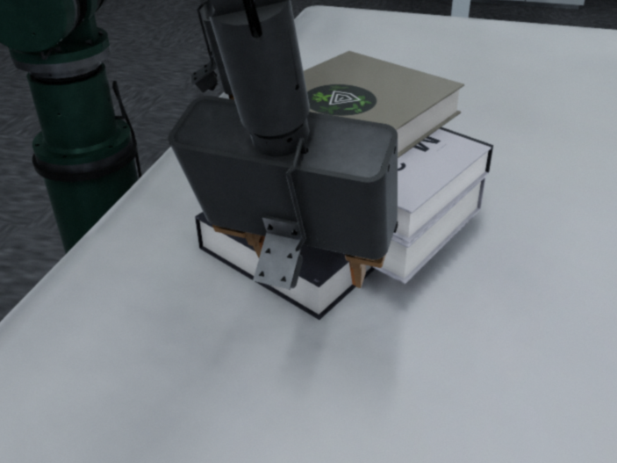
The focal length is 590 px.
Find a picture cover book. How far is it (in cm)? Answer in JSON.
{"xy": [405, 263], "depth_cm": 53.8}
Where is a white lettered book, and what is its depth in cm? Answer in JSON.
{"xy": [425, 196], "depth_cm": 52.6}
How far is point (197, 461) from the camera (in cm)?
43.9
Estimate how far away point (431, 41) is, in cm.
124.3
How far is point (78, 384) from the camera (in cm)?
49.5
